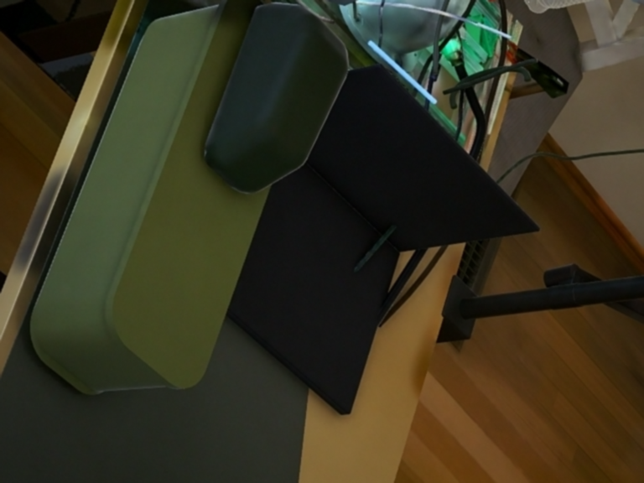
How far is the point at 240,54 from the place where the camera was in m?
2.531

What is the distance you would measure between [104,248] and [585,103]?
2.089 metres

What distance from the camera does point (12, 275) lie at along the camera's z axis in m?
2.458

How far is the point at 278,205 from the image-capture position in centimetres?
272.9

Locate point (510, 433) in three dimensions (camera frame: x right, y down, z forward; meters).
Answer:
(0.334, 0.340, 4.311)

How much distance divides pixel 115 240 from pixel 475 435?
191.1 centimetres

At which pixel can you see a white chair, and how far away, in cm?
(605,47), 372.3 cm

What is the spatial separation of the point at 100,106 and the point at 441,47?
1.573ft

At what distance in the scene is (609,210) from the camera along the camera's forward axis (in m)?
4.590

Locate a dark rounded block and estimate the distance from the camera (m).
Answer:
(289,105), 2.456 m

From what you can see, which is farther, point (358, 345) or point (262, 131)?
point (358, 345)

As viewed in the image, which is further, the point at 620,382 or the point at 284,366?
the point at 620,382

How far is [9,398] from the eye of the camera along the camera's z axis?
2.404m

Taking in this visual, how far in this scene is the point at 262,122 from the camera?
2.441 meters

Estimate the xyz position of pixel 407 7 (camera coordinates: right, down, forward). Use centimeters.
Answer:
(9.8, -26.8, 278.9)

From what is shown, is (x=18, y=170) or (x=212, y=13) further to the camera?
(x=18, y=170)

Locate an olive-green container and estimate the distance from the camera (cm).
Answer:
[144, 189], 243.7 cm

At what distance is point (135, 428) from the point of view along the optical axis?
2534mm

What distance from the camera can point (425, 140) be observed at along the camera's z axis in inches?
105.03

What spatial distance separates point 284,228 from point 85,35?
67.7cm
